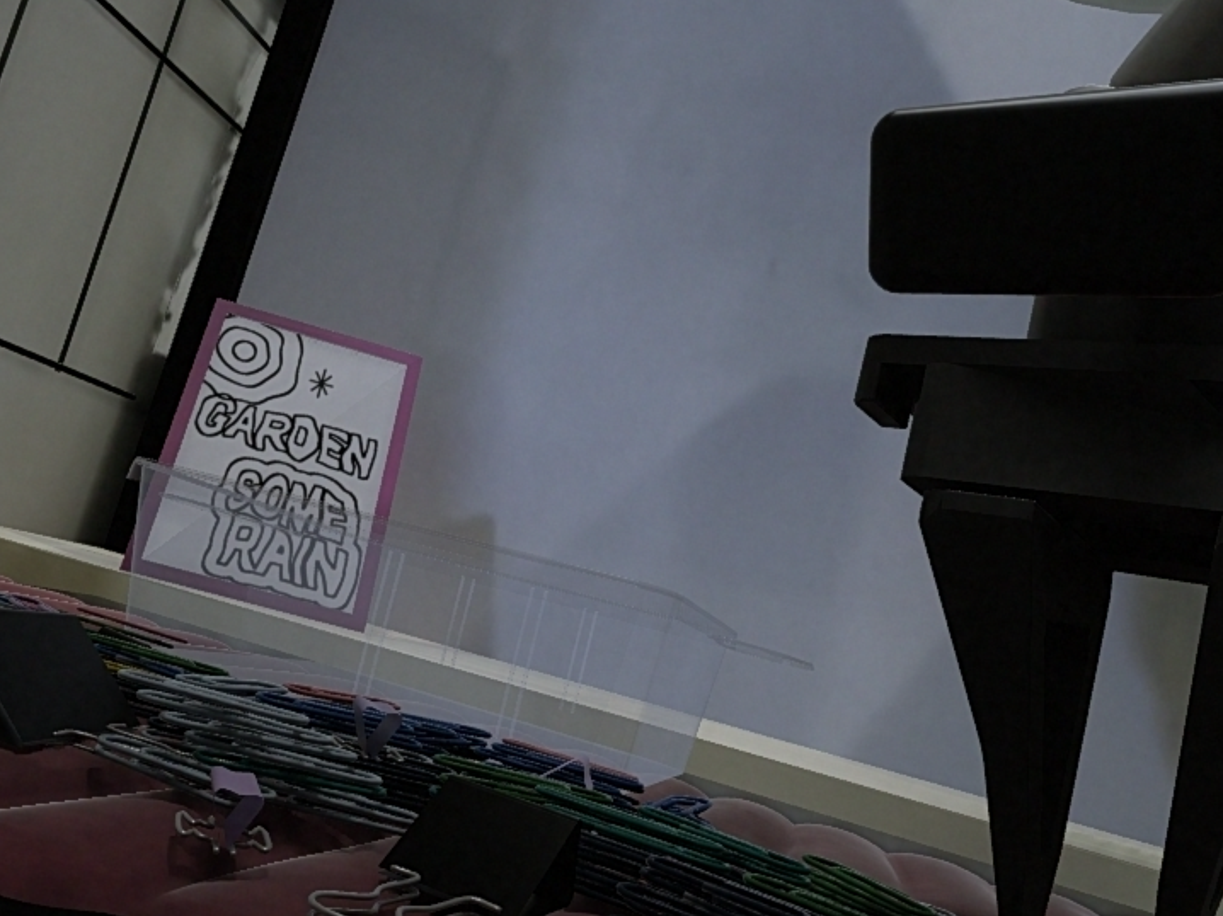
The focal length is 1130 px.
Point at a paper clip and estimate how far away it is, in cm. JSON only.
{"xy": [232, 744], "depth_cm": 16.3}
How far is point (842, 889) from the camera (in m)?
0.178
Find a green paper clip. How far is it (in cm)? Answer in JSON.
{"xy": [588, 821], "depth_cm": 16.4}
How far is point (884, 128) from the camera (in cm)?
13.9
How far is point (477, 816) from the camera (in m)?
0.149
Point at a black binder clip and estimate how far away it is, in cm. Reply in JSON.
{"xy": [464, 828], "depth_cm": 14.8}
